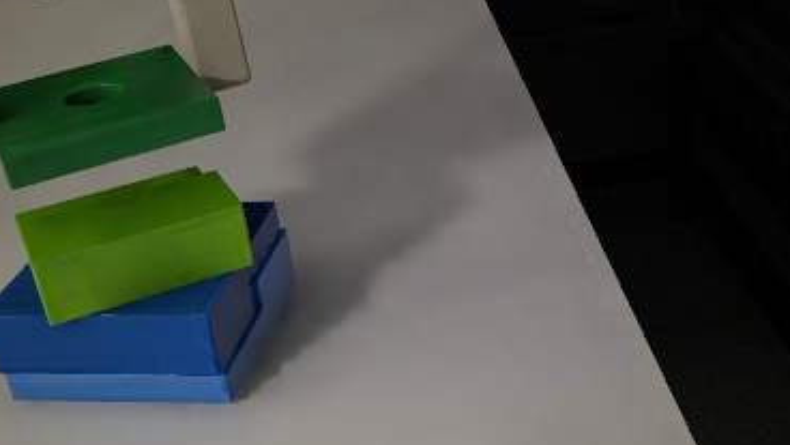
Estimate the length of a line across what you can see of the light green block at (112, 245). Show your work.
Physical span ≈ 5.9 cm
Edges: (32, 270), (242, 207)
Span in the image = sqrt((242 - 32)^2 + (270 - 207)^2) = 219 px
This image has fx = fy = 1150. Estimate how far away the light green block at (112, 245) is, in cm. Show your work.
Depth = focal length * physical span / span in the image = 1150 * 5.9 / 219 = 31.0 cm
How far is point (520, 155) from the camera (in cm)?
46.2
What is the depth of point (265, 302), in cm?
35.8
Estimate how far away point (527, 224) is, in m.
0.410
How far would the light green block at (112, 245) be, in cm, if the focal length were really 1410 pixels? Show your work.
Depth = focal length * physical span / span in the image = 1410 * 5.9 / 219 = 38.0 cm
